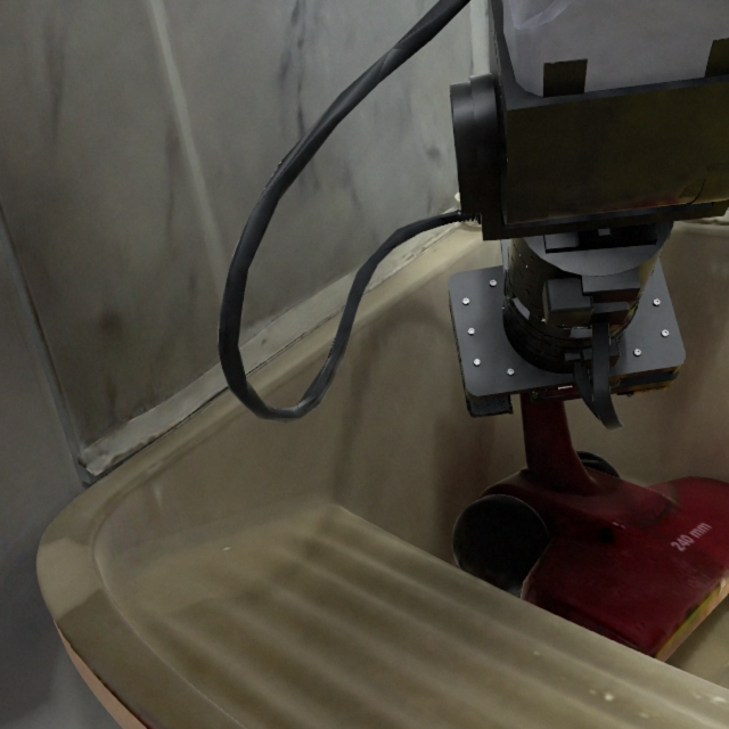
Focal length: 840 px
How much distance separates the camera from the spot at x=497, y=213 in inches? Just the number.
10.7

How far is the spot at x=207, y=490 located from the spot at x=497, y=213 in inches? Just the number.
8.1

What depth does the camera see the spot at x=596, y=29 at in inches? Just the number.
7.7

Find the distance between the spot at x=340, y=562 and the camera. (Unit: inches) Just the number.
15.1

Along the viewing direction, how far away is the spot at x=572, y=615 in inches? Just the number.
15.3

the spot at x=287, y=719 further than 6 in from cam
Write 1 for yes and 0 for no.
1

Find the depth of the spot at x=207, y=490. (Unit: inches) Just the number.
15.7

